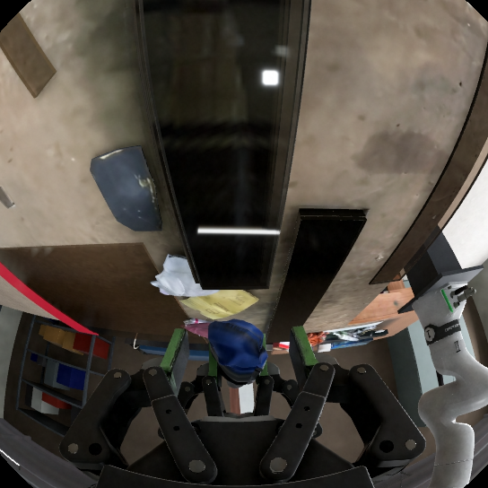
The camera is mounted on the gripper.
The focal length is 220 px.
Project the fingertip-to-black strip located at [300, 290] vector onto the approach axis: how long is it? Measure in centimeters. No need to be exact. Number only.
23

Project the fingertip-to-large brown sheet located at [117, 281] vector onto the approach axis: how long is it? Measure in centimeters. No need to be exact. Number only.
24

Project the fingertip-to-long brown strip located at [469, 168] vector onto the approach axis: how long is it? Measure in centimeters. No need to be exact. Number only.
7

Project the fingertip-to-surface at [117, 74] vector onto the approach axis: how long is it? Measure in centimeters. No need to be exact. Number only.
3

Project the fingertip-to-surface at [117, 131] vector onto the approach axis: how long is it? Measure in centimeters. No need to be exact. Number only.
7

Project the fingertip-to-surface at [395, 142] vector onto the approach axis: how long is it? Measure in centimeters. No need to be exact. Number only.
7

In this picture, the large brown sheet located at [117, 281] is left of the gripper or right?
left

